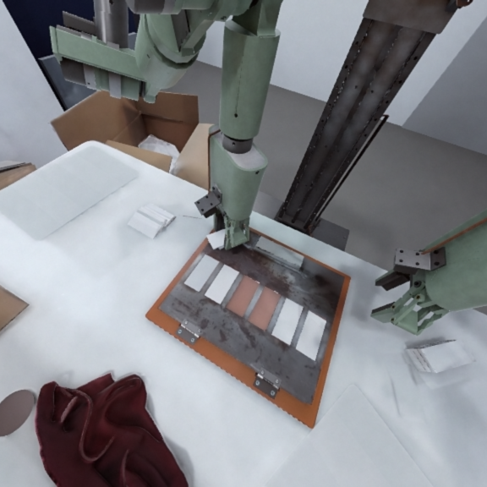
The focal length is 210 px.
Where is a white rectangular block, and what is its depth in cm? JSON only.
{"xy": [456, 351], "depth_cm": 34.5}
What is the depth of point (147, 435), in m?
0.275
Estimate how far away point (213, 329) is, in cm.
35.2
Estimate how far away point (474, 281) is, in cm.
19.8
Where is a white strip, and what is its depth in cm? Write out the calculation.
Pixel: (216, 287)
Endpoints: (212, 299), (231, 268)
Size in the image = √((231 − 212)² + (299 − 268)²) = 36 px
Actual size ≈ 7.4 cm
Distance = focal length × actual size ÷ size in the image = 210 × 7.4 ÷ 36 = 43.2 cm
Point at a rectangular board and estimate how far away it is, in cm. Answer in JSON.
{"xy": [280, 271], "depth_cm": 42.0}
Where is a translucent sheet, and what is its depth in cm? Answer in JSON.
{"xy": [93, 174], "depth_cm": 54.1}
